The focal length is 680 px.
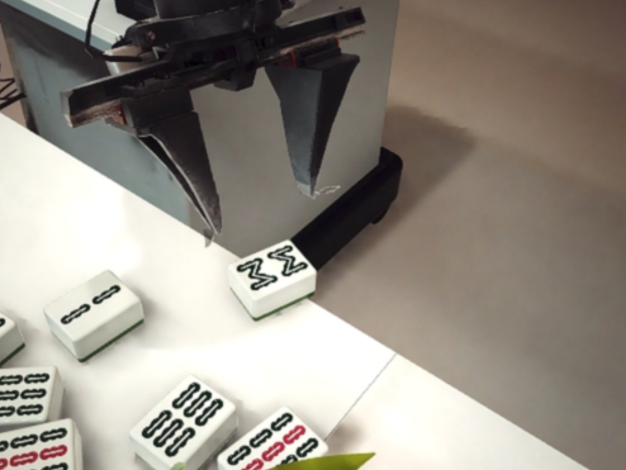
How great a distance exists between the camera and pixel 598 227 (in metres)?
1.585

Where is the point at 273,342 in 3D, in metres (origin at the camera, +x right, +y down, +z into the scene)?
(-0.023, 0.062, 0.391)

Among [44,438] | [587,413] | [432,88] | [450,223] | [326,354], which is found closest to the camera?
[44,438]

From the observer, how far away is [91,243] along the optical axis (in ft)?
1.452

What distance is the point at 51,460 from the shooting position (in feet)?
1.020

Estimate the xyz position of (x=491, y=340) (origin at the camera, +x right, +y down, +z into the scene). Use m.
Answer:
(0.352, 0.208, 1.336)

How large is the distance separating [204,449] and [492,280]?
1208mm

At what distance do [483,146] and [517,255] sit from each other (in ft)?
1.324

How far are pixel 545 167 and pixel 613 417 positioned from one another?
0.725 metres

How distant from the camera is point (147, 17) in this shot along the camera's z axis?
0.646m

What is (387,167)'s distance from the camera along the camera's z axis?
58.76 inches

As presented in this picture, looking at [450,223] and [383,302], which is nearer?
[383,302]

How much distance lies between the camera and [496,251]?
1.515m

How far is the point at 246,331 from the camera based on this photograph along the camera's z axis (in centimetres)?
39.6

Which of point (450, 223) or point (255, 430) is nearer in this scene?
point (255, 430)

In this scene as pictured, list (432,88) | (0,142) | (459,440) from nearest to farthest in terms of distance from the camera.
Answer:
(459,440)
(0,142)
(432,88)

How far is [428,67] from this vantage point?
208.0 centimetres

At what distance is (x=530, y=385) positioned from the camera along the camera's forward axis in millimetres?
1263

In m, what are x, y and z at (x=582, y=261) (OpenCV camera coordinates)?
(0.598, 0.059, 1.502)

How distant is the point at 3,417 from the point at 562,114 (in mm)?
1860

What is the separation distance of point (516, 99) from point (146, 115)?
71.64 inches

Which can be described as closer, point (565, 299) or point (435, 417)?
point (435, 417)

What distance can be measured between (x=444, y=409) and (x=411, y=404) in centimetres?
1.8
